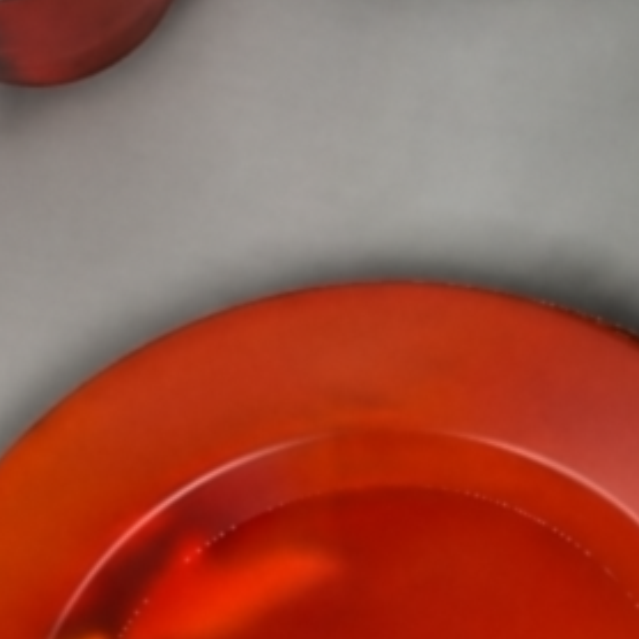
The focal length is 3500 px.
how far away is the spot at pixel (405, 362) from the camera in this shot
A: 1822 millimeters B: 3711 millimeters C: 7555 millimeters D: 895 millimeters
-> D: 895 millimeters
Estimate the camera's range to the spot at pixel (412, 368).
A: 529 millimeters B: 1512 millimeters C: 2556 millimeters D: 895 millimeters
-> D: 895 millimeters
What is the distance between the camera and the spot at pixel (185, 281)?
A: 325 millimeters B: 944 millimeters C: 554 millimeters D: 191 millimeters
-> B: 944 millimeters
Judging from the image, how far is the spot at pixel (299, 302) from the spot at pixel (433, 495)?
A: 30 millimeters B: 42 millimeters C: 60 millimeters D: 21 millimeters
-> C: 60 millimeters
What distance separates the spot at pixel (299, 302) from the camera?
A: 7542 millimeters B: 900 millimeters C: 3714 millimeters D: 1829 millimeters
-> B: 900 millimeters
